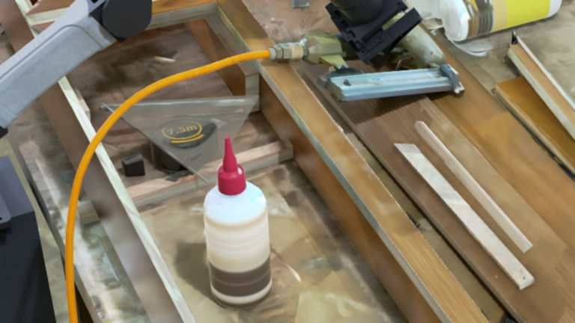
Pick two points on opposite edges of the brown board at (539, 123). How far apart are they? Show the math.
Actual size ≈ 4.0 cm
Edge pixels: (532, 131), (552, 111)
Size in the image = √((552 − 532)² + (131 − 111)²) = 28 px
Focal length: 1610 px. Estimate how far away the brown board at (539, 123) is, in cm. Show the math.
Depth = focal length × actual size / size in the image = 1610 × 4.0 / 28 = 230.0 cm
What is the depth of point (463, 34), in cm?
239.3
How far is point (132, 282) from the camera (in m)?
1.982
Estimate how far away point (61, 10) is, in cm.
231.3
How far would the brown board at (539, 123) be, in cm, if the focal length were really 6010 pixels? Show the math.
Depth = focal length × actual size / size in the image = 6010 × 4.0 / 28 = 858.6 cm
